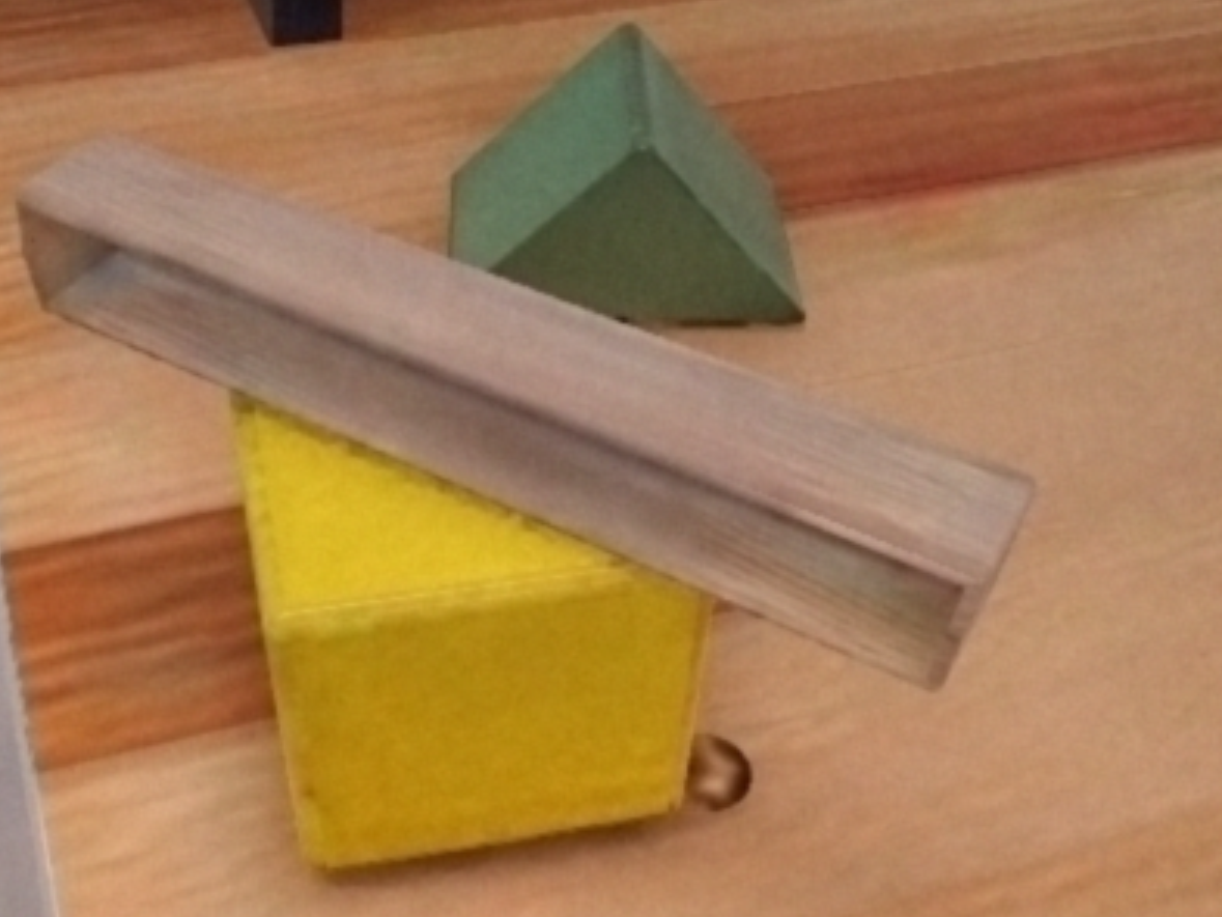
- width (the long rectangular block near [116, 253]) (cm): 1.4
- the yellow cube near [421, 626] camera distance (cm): 9.0
